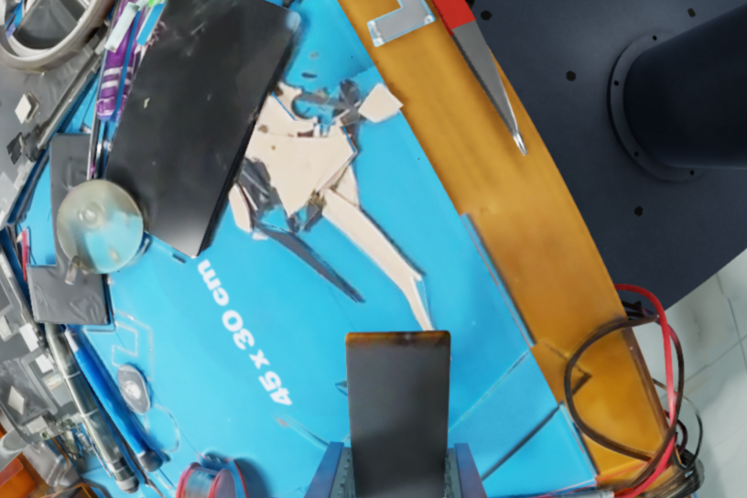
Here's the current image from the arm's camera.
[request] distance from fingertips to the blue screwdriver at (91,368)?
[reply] 0.169 m.
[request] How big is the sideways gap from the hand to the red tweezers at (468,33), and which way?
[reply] 0.026 m to the right.
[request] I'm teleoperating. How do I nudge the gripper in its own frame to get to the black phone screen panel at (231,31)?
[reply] 0.070 m to the left, 0.159 m up and 0.043 m forward.
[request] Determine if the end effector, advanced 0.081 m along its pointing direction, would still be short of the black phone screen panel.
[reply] No.
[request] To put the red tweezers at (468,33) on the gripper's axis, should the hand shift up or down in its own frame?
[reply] Up.
